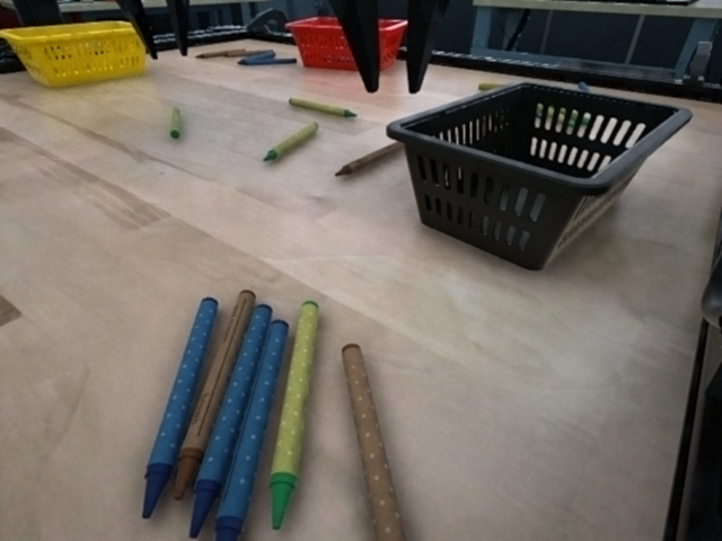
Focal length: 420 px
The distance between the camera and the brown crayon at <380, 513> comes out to 4.5 inches.
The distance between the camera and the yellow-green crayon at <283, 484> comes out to 4.8 inches.
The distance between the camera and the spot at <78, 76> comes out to 21.8 inches.
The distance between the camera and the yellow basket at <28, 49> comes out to 19.9 inches.
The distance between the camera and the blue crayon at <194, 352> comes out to 6.3 inches.
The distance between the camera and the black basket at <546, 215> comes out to 7.5 inches.
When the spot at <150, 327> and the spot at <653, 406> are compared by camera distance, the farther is the spot at <150, 327>.
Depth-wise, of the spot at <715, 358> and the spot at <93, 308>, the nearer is the spot at <715, 358>.
